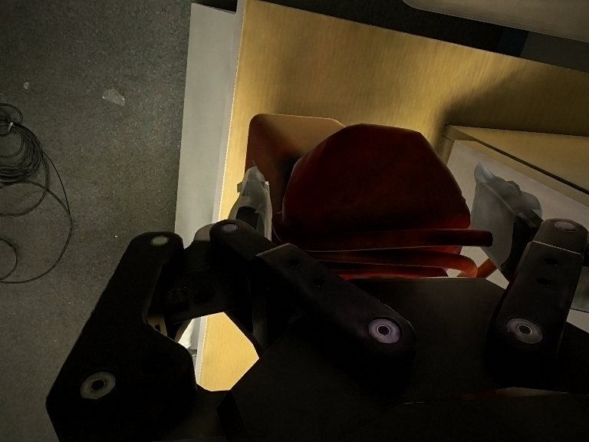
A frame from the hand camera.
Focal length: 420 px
[request] Could you estimate how far the spot at pixel (176,361) is from the camera?
[reply] approximately 74 mm
[request] Camera-to-spot at pixel (279,434) range?
[reply] approximately 65 mm
[request] What's the straight distance from the spot at pixel (330,153) over to the spot at pixel (532,93)?
[reply] approximately 315 mm
